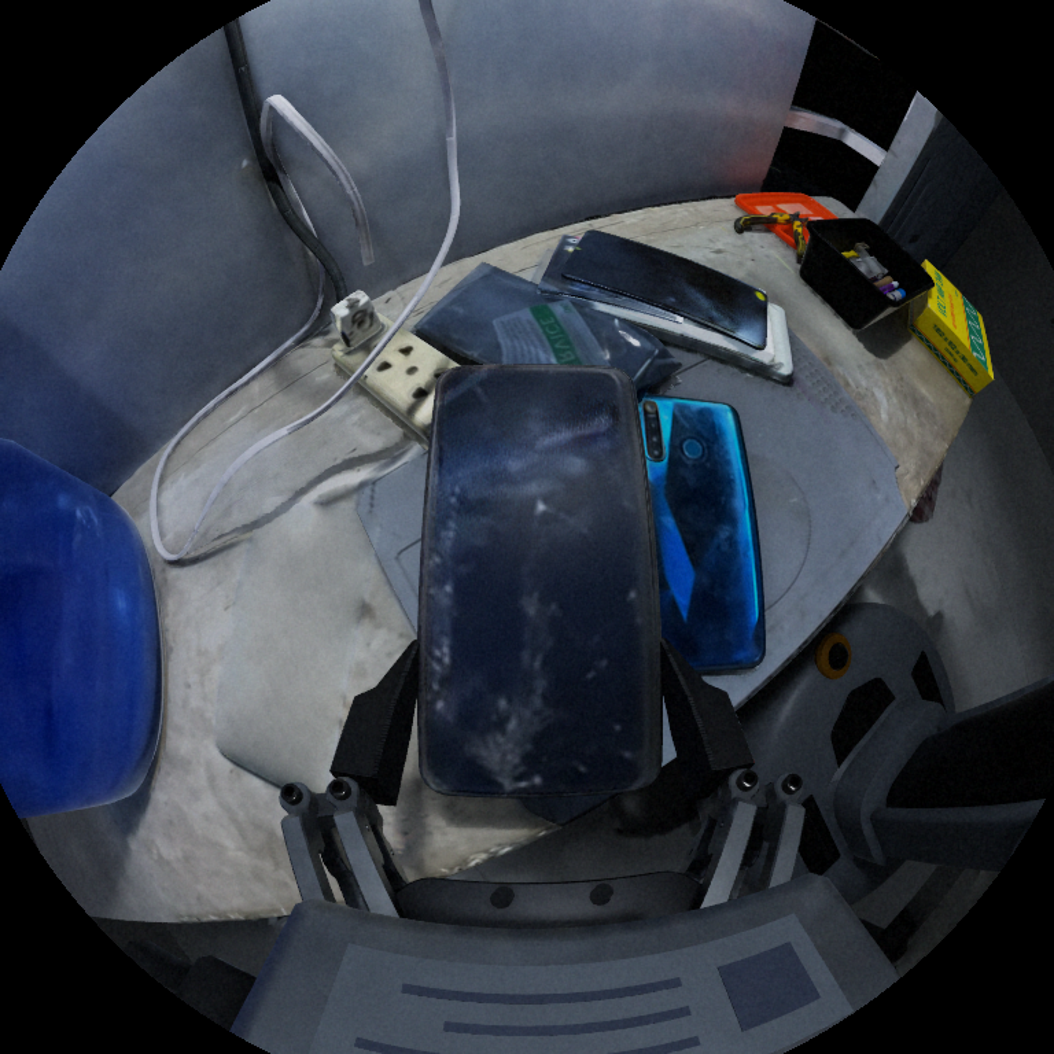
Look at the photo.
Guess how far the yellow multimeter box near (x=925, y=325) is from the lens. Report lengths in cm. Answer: From where the picture was taken, the yellow multimeter box near (x=925, y=325) is about 24.9 centimeters away.
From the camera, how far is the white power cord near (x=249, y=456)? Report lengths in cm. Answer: The white power cord near (x=249, y=456) lies at roughly 18.1 centimeters from the camera.
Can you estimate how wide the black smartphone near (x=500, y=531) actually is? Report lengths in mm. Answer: Side to side, the width of the black smartphone near (x=500, y=531) is about 86 millimeters.
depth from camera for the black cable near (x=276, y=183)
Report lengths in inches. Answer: Looking through the camera, the black cable near (x=276, y=183) is about 5.8 inches away.
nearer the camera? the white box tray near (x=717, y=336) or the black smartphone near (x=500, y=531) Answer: Of the white box tray near (x=717, y=336) and the black smartphone near (x=500, y=531), the lower depth value goes to the black smartphone.
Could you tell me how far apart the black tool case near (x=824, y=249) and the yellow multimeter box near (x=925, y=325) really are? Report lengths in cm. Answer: The yellow multimeter box near (x=925, y=325) lies at a distance from the black tool case near (x=824, y=249) of about 17.7 centimeters.
